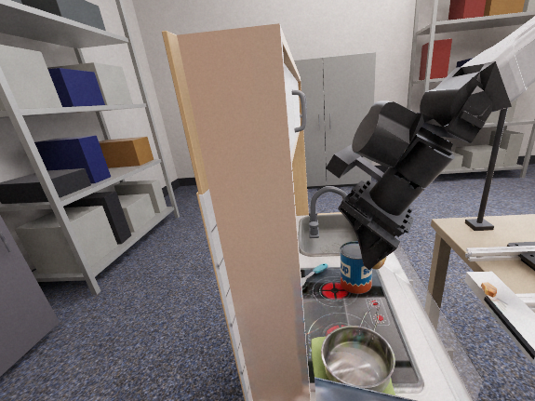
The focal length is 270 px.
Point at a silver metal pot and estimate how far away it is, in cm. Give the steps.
Location: (358, 354)
Edges: (322, 362), (388, 343)
Span in the image = √((388 - 322)² + (362 - 343)²) = 69 px
Real span ≈ 10.0 cm
Depth = focal length · real span / span in the image = 270 · 10.0 / 69 = 39.1 cm
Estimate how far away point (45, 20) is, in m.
1.310
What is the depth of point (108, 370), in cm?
102.0
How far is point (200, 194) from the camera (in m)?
0.230
